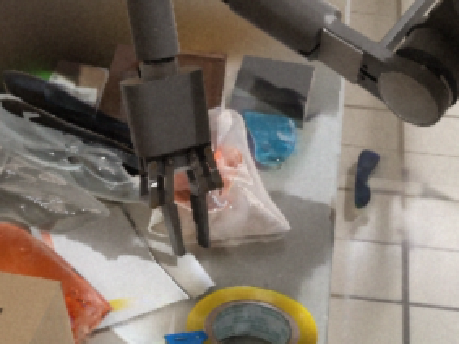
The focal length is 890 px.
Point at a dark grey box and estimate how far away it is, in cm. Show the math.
Position in the image: (283, 83)
Opposite edges: (233, 84), (309, 97)
Size in pixels = √((309 − 233)² + (97 − 84)²) = 77 px
Actual size ≈ 11.1 cm
Distance from the camera = focal length × actual size ÷ size in pixels = 890 × 11.1 ÷ 77 = 128.3 cm
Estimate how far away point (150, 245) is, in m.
1.062
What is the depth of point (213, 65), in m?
1.244
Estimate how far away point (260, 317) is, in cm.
94.7
